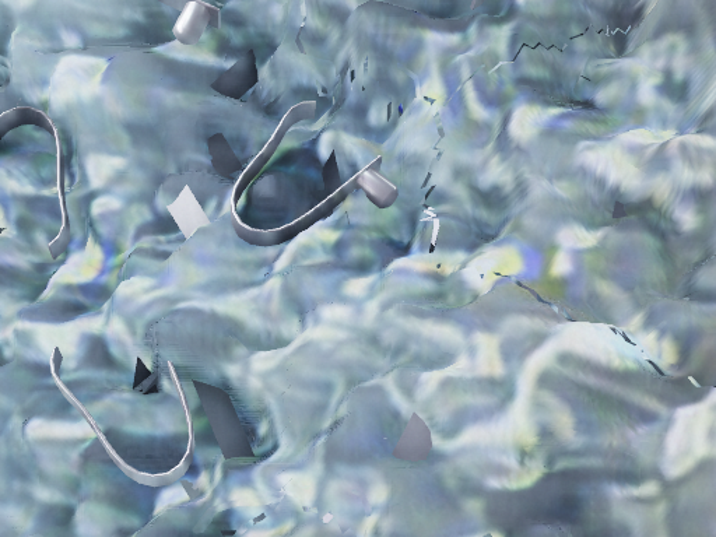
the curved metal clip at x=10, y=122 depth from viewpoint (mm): 249
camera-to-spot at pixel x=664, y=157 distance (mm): 229
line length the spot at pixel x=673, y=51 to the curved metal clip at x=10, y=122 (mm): 145
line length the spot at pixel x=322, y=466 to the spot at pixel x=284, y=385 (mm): 19
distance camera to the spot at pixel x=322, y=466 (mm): 211
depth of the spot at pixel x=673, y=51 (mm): 248
